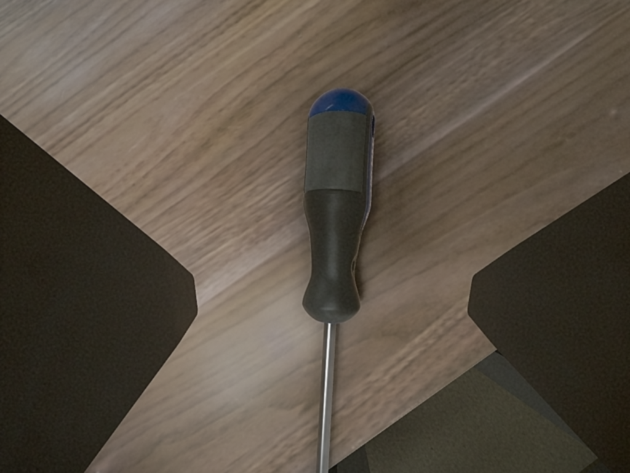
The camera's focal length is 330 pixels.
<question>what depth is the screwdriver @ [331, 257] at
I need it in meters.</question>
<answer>0.154m.</answer>
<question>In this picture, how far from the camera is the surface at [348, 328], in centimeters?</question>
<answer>It's 17.7cm away.</answer>
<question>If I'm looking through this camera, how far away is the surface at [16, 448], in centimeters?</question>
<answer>3.8cm from the camera.</answer>
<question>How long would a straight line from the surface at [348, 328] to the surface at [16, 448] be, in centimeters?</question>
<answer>Roughly 15.1cm in a straight line.</answer>
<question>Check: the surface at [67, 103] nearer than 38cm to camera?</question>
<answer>yes</answer>
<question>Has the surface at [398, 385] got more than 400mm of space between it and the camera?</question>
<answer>no</answer>
